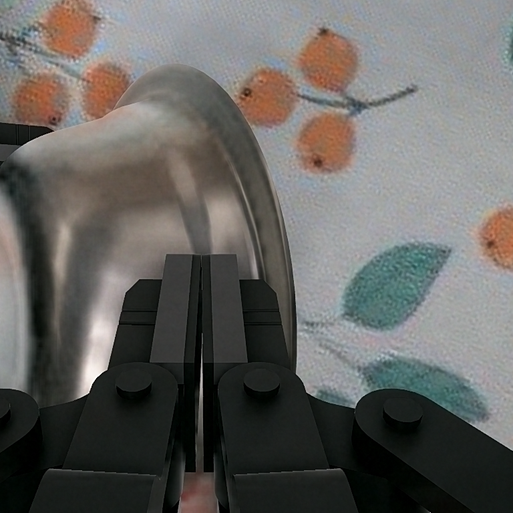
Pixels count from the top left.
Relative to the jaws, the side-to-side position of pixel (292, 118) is 3 cm to the right.
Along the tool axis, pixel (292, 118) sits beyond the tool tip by 14 cm.
